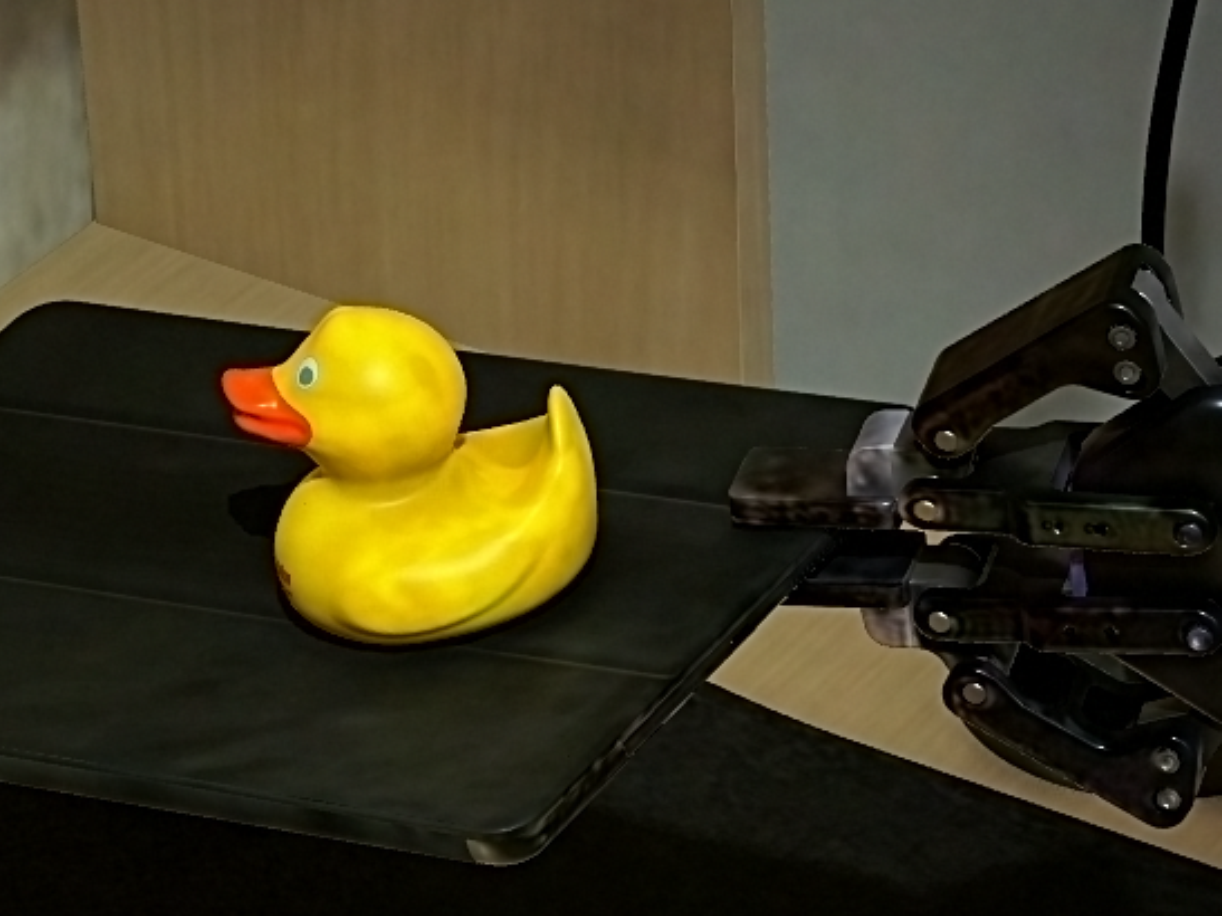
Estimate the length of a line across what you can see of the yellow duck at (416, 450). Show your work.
Real span ≈ 7.1 cm
Opposite edges: (374, 308), (470, 632)
Span in the image = sqrt((470 - 374)^2 + (632 - 308)^2) = 338 px
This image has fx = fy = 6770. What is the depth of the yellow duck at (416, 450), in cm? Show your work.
Distance from the camera = focal length * real span / span in the image = 6770 * 7.1 / 338 = 142.2 cm
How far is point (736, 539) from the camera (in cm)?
145.1
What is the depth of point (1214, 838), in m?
1.898
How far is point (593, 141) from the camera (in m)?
2.026
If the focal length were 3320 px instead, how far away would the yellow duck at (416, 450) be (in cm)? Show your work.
Distance from the camera = focal length * real span / span in the image = 3320 * 7.1 / 338 = 69.7 cm
